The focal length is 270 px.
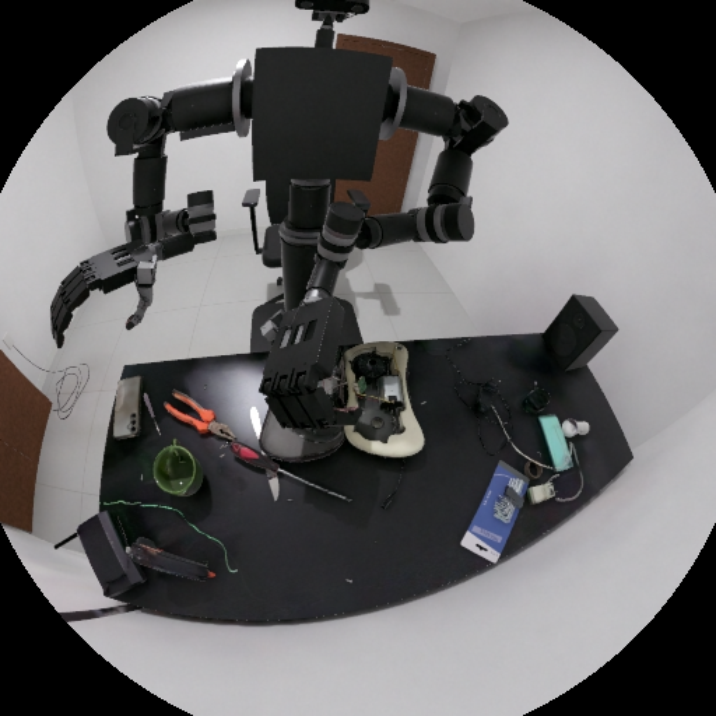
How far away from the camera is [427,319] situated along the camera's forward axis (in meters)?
2.062

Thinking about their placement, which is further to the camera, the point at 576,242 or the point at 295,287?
the point at 576,242

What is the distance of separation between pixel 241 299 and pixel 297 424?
1.827m

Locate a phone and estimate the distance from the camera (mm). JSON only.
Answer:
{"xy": [132, 425], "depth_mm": 468}

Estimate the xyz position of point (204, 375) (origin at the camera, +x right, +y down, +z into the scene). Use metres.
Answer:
(-0.379, 0.043, 0.598)

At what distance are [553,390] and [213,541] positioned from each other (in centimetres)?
99.4

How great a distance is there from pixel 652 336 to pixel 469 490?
1158 millimetres

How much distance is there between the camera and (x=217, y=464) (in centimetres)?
47.6

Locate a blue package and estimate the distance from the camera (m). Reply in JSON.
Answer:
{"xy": [499, 499], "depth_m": 0.495}

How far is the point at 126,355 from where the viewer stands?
1.474 metres

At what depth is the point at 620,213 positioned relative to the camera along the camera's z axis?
2.376 ft

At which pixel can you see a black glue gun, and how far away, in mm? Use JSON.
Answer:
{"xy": [158, 557], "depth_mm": 263}

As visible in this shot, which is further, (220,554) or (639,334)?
(639,334)

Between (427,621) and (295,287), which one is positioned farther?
(295,287)

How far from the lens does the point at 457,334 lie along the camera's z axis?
6.583 feet

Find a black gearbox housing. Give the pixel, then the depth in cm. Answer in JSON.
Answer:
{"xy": [367, 420], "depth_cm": 55.7}

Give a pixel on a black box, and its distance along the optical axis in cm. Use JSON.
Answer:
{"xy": [113, 541], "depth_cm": 29.2}

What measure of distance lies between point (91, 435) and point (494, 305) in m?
2.959

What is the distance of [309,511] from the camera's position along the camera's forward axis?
0.454 meters

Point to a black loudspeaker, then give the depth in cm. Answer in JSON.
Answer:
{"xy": [576, 337], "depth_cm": 70.6}

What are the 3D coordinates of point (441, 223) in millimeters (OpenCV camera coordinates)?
(196, -317, 563)

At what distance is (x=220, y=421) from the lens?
1.755ft

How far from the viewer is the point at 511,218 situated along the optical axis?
149.1 cm
